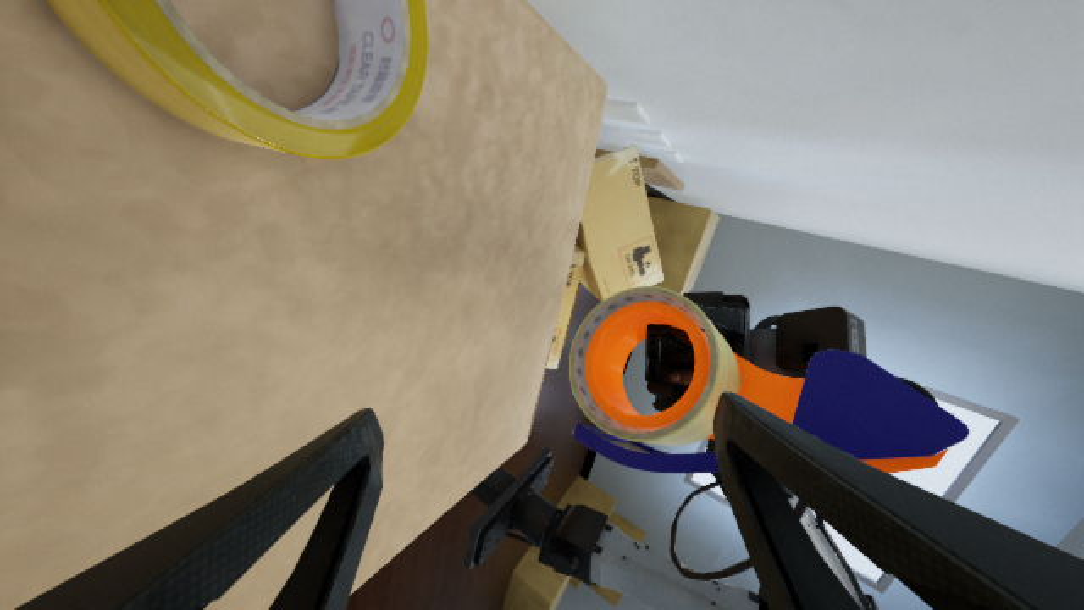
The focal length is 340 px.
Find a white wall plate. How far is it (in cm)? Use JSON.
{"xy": [615, 114], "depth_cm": 60.0}
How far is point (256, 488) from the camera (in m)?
0.062
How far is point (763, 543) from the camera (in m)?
0.075
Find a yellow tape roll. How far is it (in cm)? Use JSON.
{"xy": [388, 83], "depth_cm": 14.6}
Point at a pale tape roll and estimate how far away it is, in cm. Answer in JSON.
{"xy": [730, 382], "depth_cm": 18.0}
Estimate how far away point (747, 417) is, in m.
0.080
